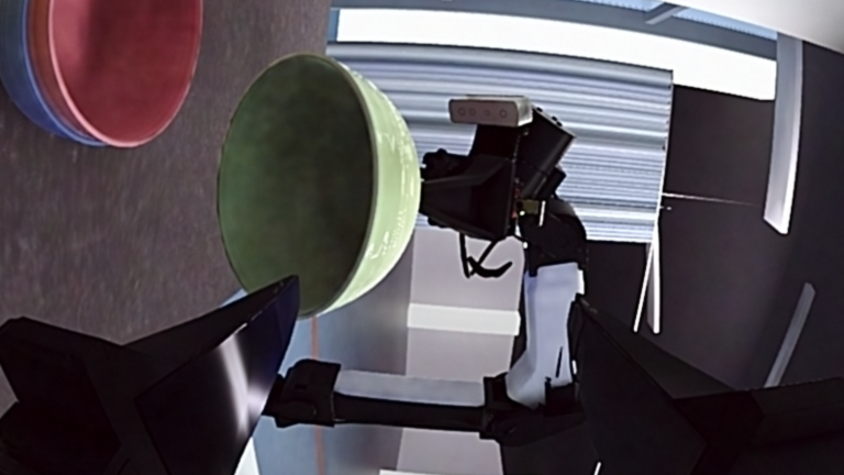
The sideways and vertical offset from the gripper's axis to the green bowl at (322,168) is 0.089 metres to the left and 0.015 metres down.
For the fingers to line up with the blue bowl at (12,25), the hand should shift 0.208 metres to the left.
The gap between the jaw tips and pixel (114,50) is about 0.299 metres.
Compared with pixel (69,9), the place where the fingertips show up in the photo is lower.
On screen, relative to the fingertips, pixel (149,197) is higher.
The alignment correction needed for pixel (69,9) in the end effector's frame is 0.244 metres to the left and 0.115 metres up.
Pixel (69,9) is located 0.299 metres from the end effector's fingertips.
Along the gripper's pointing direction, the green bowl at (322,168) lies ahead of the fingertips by 0.192 metres.
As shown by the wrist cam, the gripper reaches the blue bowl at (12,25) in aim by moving up.
